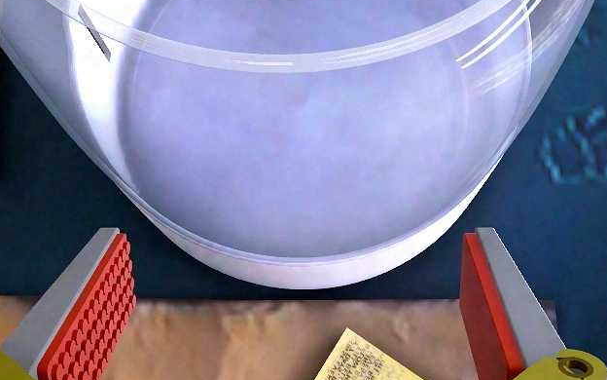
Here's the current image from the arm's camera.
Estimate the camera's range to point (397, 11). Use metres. The depth is 0.364 metres.
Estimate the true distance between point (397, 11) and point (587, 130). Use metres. Best guess: 0.105 metres.
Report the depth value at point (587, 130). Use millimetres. About 352 millimetres from the camera.
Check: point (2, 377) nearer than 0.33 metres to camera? Yes
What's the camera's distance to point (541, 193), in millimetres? Roughly 344 millimetres.
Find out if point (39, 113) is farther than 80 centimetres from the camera No
